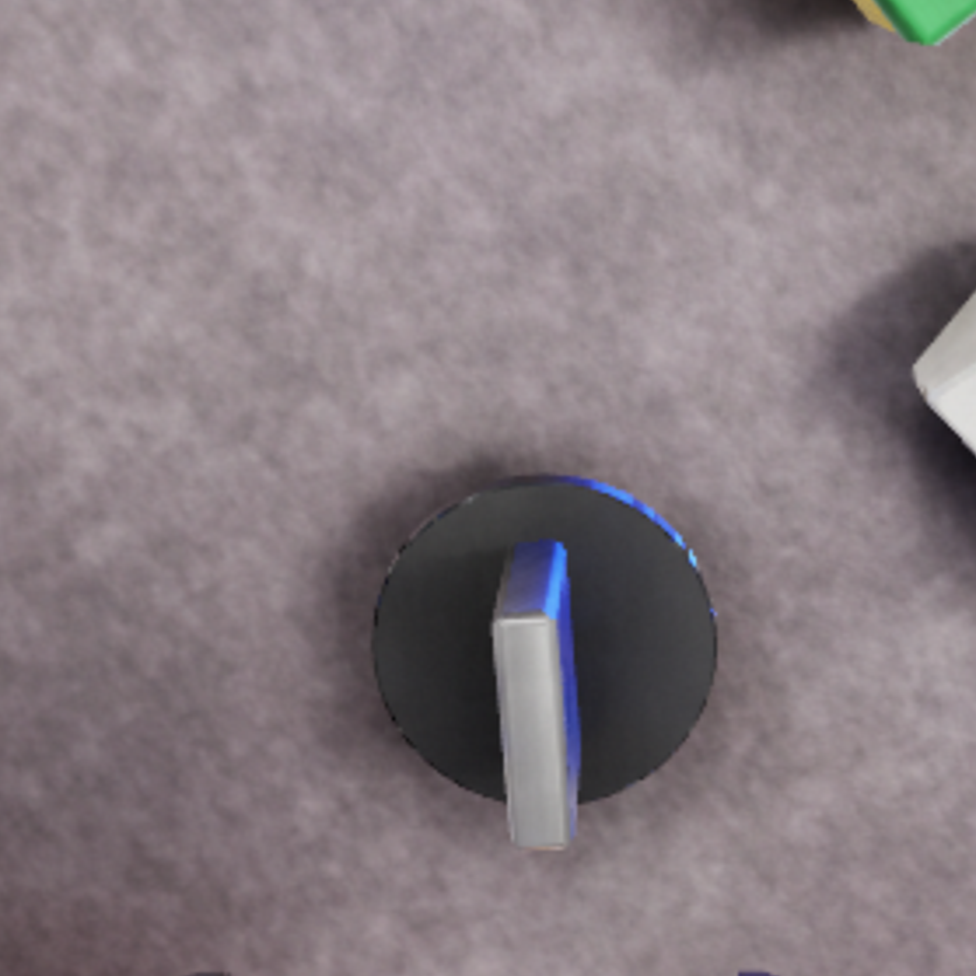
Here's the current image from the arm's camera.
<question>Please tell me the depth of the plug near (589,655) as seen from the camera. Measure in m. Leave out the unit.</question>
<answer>0.172</answer>
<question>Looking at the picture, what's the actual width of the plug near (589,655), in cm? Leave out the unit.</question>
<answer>3.0</answer>
